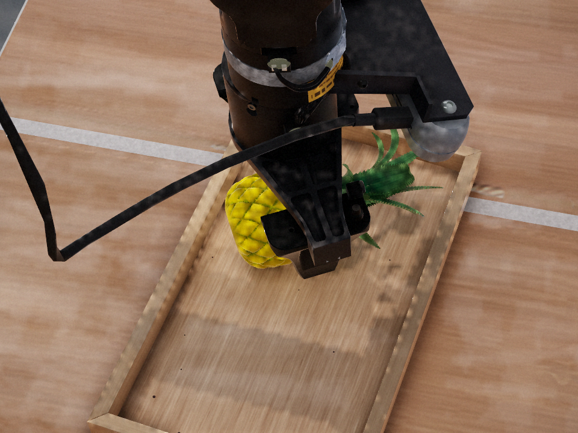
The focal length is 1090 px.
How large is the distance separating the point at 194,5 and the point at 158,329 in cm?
28.0

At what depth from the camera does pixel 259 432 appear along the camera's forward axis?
617 mm

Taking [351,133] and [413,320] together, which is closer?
[413,320]

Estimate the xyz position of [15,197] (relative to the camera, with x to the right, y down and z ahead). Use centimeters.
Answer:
(-18.1, -1.3, 72.0)

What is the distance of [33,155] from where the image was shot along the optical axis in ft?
2.424

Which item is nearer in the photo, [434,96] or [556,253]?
[434,96]

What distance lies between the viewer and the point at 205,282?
26.45 inches

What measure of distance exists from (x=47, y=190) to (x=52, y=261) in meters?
0.057

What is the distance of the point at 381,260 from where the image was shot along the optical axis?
0.679 metres

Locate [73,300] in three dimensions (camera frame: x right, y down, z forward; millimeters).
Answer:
(-134, 53, 675)

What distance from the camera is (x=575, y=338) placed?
0.656 meters

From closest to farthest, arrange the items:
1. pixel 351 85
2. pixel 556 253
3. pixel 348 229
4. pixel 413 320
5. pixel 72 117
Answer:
pixel 351 85 < pixel 348 229 < pixel 413 320 < pixel 556 253 < pixel 72 117

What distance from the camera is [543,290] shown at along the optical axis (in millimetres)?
675

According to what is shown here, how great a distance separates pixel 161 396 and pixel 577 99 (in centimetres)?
35.6

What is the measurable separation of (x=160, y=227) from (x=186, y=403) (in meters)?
0.130

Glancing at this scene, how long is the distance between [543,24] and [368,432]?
0.359 m

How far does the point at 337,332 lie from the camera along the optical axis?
65.1 centimetres

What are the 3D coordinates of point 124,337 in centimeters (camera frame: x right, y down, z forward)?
(-10.0, 7.4, 66.0)

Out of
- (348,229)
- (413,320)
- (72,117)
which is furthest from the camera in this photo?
(72,117)

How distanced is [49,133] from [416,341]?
0.955ft

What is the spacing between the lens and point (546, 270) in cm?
68.3

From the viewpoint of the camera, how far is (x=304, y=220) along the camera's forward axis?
0.552 m

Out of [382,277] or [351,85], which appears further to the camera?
[382,277]
